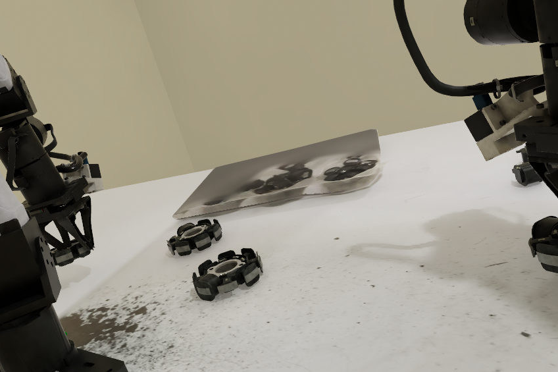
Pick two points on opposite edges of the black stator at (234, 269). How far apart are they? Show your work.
Real span: about 8.3 cm
Edge pixels: (194, 285), (261, 260)
Span in pixels = sqrt((261 - 194)^2 + (285 - 260)^2) = 72 px
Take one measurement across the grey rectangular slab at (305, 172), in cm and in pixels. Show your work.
Real span: about 38.5 cm
Edge pixels: (182, 203), (380, 154)
Span in pixels = sqrt((380 - 182)^2 + (203 - 154)^2) = 204 px
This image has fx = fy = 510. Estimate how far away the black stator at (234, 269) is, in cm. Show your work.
Distance = focal length * real span / span in pixels = 510 * 8.3 / 72 = 58.8 cm
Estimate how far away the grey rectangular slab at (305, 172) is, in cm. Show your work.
Distance = focal length * real span / span in pixels = 510 * 38.5 / 204 = 96.2 cm
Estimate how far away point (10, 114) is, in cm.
73.3
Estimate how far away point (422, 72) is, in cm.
46.8
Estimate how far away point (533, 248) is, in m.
0.41
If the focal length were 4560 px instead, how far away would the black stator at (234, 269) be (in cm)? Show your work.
Distance = focal length * real span / span in pixels = 4560 * 8.3 / 72 = 525.7 cm
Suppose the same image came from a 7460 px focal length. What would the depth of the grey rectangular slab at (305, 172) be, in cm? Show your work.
Distance = focal length * real span / span in pixels = 7460 * 38.5 / 204 = 1407.9 cm
